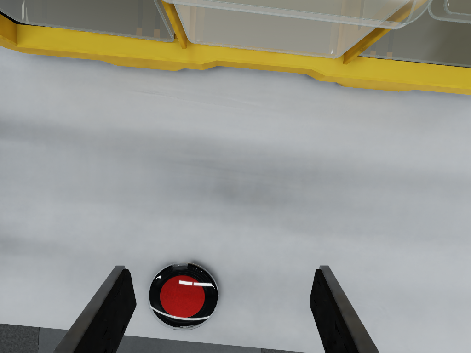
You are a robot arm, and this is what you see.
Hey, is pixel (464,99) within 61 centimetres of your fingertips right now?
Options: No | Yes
Yes

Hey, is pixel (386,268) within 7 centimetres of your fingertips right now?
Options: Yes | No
No

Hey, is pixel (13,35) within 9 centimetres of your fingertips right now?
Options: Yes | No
No

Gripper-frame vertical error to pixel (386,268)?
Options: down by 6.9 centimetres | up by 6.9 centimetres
down by 6.9 centimetres

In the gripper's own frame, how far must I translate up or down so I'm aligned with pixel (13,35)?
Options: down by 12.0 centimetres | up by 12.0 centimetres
up by 12.0 centimetres

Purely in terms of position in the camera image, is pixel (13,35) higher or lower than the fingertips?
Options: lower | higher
higher

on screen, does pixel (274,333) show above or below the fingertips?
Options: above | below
below

